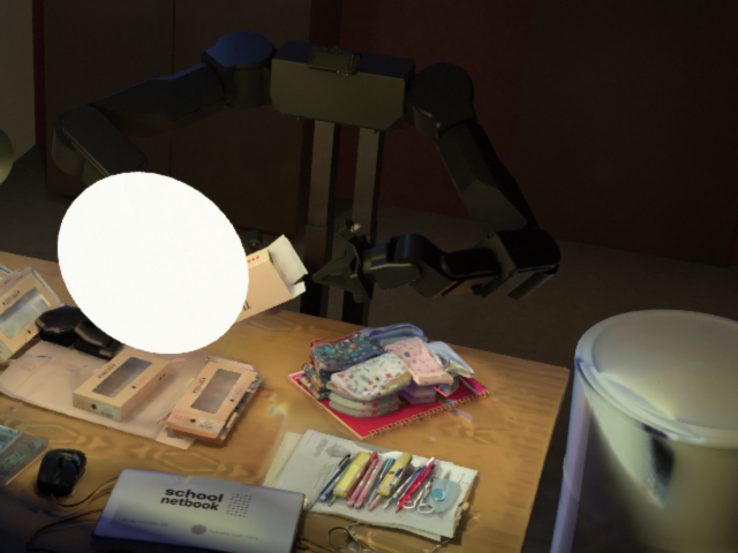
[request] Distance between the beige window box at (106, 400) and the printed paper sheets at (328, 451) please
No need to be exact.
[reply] 0.4 m
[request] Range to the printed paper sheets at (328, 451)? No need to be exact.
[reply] 2.5 m
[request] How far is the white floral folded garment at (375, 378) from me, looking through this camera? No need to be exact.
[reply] 2.5 m
